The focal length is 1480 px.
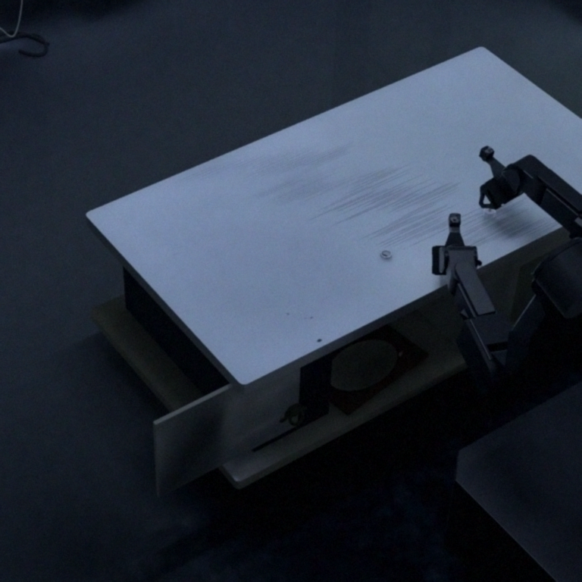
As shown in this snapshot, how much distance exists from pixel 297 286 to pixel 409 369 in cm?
43.8

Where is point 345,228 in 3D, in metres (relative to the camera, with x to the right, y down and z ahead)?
(0.133, -0.151, 3.570)

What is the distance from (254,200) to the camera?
3.636 metres

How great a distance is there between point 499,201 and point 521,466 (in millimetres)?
627

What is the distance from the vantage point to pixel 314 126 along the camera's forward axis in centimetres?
385.8

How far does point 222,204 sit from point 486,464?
90.6cm

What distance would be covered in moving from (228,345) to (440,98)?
1.083 metres

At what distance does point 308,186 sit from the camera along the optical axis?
3682mm

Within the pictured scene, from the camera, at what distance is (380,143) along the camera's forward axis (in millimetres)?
3813

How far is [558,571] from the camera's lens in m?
3.115

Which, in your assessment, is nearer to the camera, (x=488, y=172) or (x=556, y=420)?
(x=556, y=420)

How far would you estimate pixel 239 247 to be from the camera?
11.516ft

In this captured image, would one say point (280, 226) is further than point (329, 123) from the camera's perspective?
No

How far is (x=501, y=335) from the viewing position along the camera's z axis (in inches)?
122.32

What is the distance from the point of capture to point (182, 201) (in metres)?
3.624

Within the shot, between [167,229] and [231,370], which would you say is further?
[167,229]

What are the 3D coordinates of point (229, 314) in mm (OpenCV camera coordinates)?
(-140, 54, 3345)
